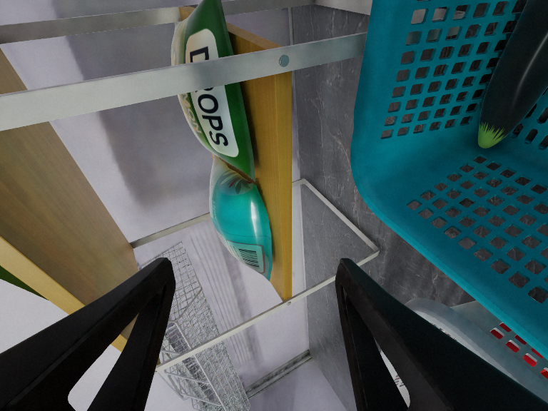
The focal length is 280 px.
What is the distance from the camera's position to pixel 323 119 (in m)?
0.419

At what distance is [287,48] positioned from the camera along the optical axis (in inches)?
6.02

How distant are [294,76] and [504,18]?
0.330 metres

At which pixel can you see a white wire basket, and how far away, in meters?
[160,376], 0.684 meters

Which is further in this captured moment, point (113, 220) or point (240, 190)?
point (113, 220)

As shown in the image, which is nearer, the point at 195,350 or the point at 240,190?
the point at 240,190

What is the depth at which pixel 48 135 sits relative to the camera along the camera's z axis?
267 millimetres

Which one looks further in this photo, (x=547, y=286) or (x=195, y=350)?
(x=195, y=350)

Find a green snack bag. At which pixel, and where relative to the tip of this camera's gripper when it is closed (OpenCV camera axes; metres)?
[224,130], offset (-0.033, -0.089, 0.105)

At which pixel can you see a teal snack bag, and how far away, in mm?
(247, 207), 274 mm

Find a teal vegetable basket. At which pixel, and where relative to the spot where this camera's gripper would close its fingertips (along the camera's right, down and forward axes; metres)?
[388,171], offset (0.098, -0.056, 0.099)

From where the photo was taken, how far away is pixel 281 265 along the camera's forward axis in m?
0.300

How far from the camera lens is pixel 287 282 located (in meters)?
0.326

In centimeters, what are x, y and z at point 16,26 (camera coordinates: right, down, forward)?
(-21.7, -15.1, 23.5)

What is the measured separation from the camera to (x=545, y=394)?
154 millimetres

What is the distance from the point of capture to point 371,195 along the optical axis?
217 mm

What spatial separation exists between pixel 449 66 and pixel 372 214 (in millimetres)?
243

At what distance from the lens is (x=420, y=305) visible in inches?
8.46

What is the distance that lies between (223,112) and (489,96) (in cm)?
18.8

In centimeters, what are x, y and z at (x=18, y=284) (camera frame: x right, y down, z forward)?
(-15.8, 4.9, 17.2)

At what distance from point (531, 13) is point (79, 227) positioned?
0.353 m
